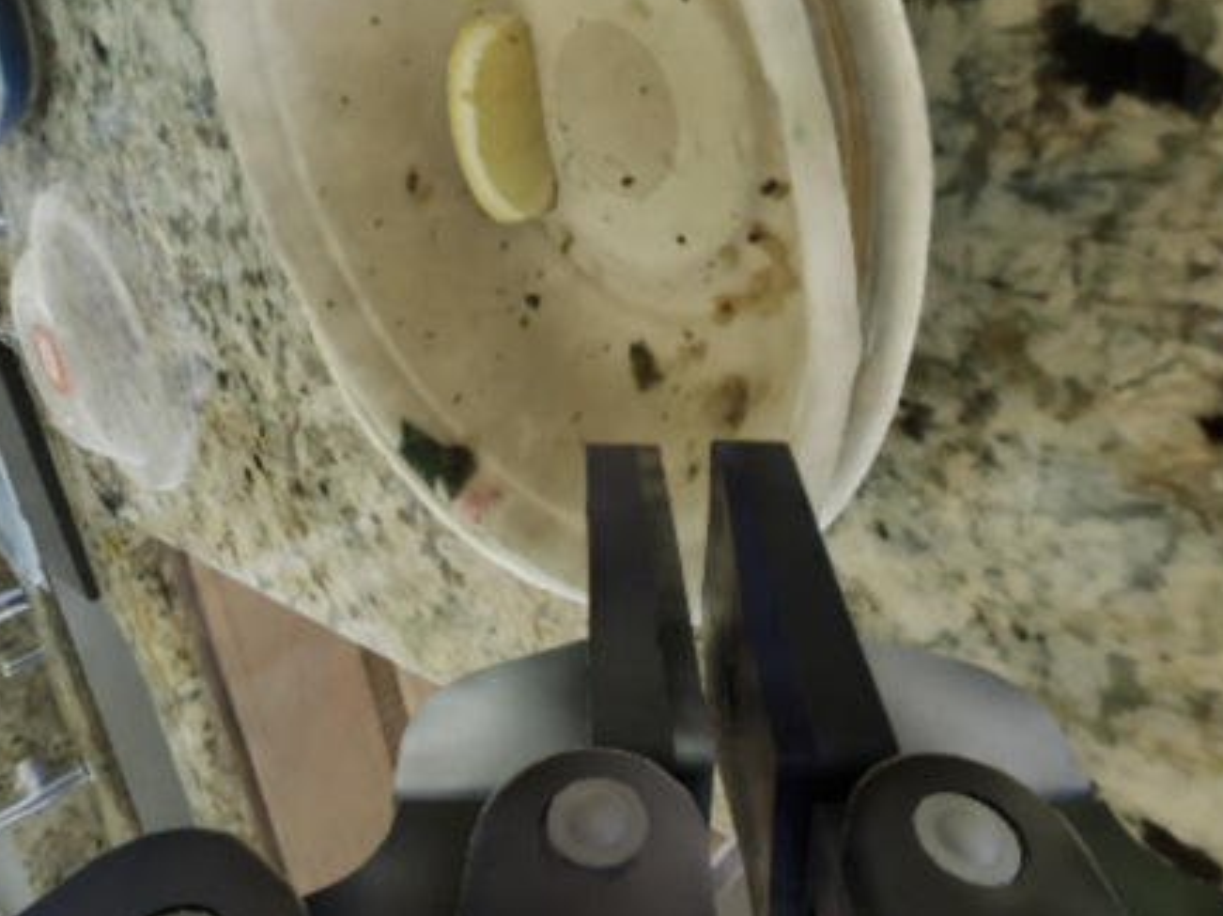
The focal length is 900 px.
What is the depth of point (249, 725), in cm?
87.3
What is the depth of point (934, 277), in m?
0.199
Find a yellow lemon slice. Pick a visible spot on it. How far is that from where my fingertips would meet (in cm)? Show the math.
Where the fingertips would meet: pixel (684, 527), depth ~ 9.1 cm
Yellow lemon slice: pixel (503, 102), depth ~ 23.3 cm
Forward = object depth - fingertip depth = 23.3 - 9.1 = 14.2 cm
Right of the fingertips ~ -3.1 cm
Down from the fingertips ~ -8.1 cm
Distance = sqrt(forward**2 + right**2 + down**2) = sqrt(14.2**2 + (-3.1)**2 + (-8.1)**2) = 16.6 cm
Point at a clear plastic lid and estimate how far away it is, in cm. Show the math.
Location: (88, 370)
Edge pixels: (43, 191), (142, 487)
Size in the image = sqrt((142 - 43)**2 + (487 - 191)**2) = 312 px
Physical size ~ 20.9 cm
Depth = focal length * physical size / size in the image = 900 * 20.9 / 312 = 60.3 cm
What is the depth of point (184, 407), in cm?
55.3
